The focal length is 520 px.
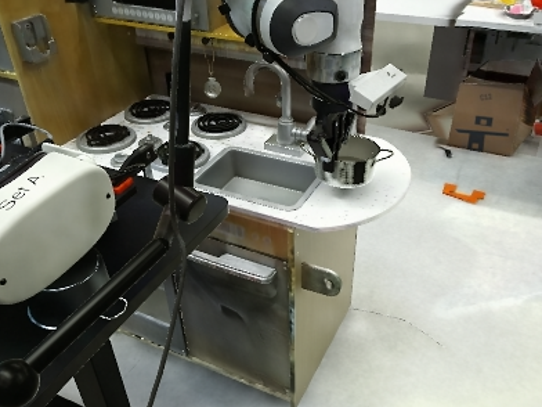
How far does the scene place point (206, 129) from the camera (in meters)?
1.247

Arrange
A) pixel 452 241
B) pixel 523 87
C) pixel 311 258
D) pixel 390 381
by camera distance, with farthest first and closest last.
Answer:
pixel 523 87, pixel 452 241, pixel 390 381, pixel 311 258

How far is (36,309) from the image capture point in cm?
56.7

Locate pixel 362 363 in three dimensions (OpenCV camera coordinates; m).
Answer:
(0.245, 0.426, 1.381)

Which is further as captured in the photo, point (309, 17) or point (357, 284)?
point (357, 284)

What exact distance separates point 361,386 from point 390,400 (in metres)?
0.079

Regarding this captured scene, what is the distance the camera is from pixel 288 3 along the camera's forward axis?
0.720m

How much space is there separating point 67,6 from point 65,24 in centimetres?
3.7

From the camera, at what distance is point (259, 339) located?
3.944ft

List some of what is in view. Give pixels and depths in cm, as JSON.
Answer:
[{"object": "sink basin", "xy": [296, 179], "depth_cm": 115.2}, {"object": "cabinet door", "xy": [246, 338], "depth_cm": 122.3}, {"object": "white vr headset", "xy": [25, 213], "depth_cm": 49.1}, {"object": "silver pot", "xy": [360, 165], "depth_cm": 95.4}, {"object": "big carton", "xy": [505, 104], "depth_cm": 215.2}]

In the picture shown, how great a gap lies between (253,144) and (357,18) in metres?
0.479

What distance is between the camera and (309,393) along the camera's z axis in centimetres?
131.0

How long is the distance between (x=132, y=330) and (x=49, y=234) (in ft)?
3.264

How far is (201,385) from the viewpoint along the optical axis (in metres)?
1.344

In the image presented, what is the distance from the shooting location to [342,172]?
960 millimetres

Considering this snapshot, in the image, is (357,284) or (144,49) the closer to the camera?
(144,49)

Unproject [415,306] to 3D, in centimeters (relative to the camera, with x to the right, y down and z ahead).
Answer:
(43.2, 30.8, 154.5)

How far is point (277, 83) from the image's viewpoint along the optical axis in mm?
1275
